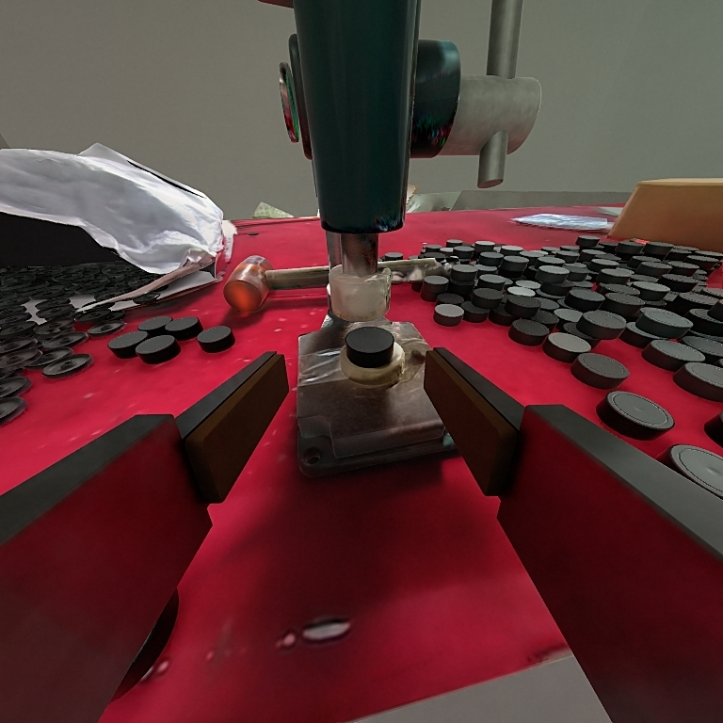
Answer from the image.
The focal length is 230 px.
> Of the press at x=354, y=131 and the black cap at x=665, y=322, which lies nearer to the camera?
The press.
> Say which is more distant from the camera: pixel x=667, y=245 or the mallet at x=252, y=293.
Pixel x=667, y=245.
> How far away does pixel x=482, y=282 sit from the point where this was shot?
32.6 centimetres.
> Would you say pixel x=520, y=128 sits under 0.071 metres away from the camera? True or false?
False.
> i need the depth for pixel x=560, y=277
30.2 centimetres.
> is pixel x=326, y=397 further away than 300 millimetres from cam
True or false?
False.
